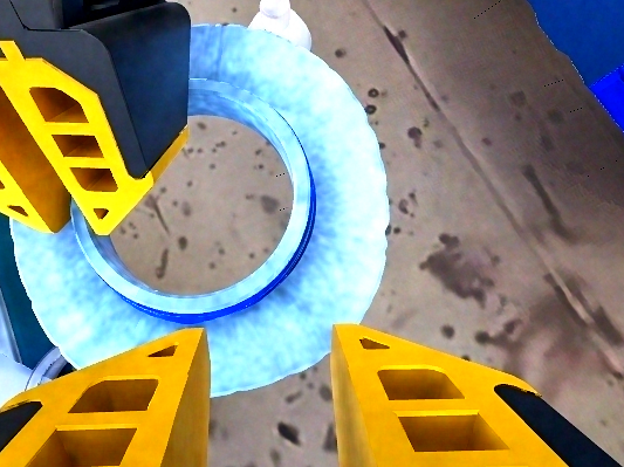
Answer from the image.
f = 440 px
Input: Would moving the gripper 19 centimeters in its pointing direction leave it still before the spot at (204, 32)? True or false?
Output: false
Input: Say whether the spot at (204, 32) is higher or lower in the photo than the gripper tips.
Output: higher
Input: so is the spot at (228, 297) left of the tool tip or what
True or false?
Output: true
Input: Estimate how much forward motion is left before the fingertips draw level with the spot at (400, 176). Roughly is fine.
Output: 20 centimeters
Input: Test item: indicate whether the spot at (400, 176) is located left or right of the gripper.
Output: right
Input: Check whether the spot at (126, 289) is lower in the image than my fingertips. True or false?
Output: false
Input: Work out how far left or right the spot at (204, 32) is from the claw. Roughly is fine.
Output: left by 2 centimeters
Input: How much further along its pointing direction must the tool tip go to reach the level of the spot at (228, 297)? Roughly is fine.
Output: 3 centimeters
